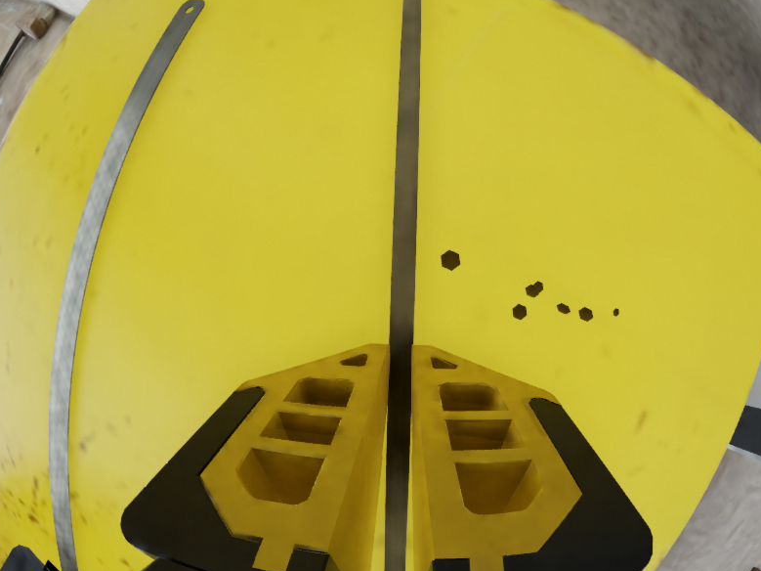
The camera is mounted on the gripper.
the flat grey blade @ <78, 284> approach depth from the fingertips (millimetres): 9
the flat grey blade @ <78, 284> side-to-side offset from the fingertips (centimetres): left: 11.3
